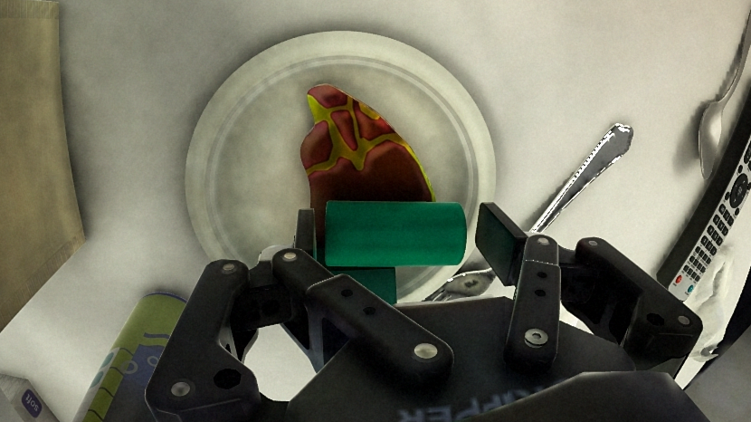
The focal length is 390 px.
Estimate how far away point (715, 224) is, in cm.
20.9
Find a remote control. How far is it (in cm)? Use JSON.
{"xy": [734, 183], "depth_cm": 20.0}
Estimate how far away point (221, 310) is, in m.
0.090
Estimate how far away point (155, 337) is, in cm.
16.9
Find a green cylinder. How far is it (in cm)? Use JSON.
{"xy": [436, 225], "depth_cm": 15.9}
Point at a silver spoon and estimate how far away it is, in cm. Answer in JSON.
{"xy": [711, 135], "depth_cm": 20.5}
